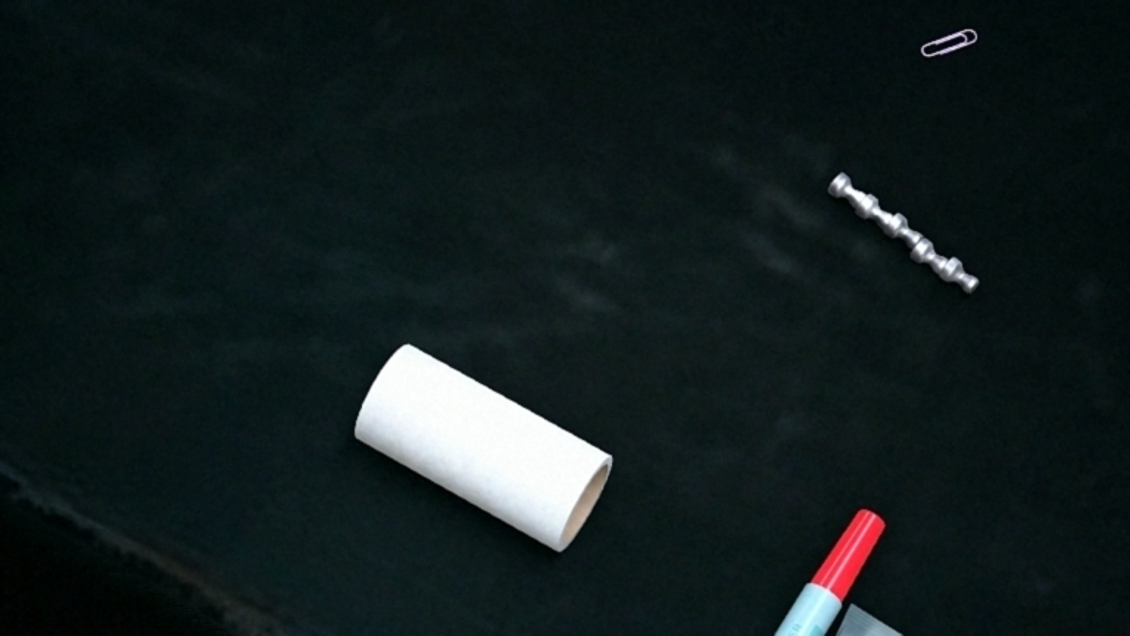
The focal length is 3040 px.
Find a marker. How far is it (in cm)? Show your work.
Pixel: (824, 607)
Edge pixels: (791, 606), (828, 629)
Apparent size = √((828 − 791)² + (629 − 606)²) = 44 px
Actual size ≈ 1.8 cm
Depth = focal length × actual size / apparent size = 3040 × 1.8 / 44 = 124.4 cm
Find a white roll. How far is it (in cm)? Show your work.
Pixel: (533, 488)
Edge pixels: (372, 385), (592, 508)
Apparent size = √((592 − 372)² + (508 − 385)²) = 252 px
Actual size ≈ 10.9 cm
Depth = focal length × actual size / apparent size = 3040 × 10.9 / 252 = 131.5 cm
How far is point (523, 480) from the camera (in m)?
1.254
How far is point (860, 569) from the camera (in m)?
1.276
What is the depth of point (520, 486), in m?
1.254
